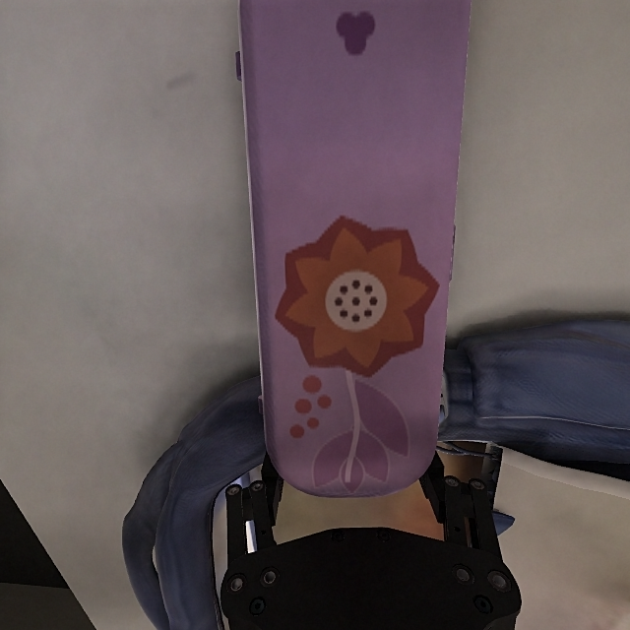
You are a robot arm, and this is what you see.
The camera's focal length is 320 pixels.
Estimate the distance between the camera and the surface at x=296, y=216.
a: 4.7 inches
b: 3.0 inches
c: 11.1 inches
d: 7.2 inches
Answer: a
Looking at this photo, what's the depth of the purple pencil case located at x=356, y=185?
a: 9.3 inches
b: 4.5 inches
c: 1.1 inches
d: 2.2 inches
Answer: b
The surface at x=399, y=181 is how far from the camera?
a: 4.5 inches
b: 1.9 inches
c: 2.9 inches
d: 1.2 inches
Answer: a
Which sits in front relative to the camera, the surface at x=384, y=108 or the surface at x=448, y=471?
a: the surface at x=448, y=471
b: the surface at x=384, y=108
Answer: b
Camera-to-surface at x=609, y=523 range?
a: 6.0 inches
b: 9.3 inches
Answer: a
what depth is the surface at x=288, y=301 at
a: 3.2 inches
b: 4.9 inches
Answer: b
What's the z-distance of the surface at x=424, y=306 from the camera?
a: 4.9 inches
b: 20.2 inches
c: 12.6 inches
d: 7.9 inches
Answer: a
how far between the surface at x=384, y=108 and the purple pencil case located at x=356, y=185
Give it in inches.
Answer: 1.0 inches.
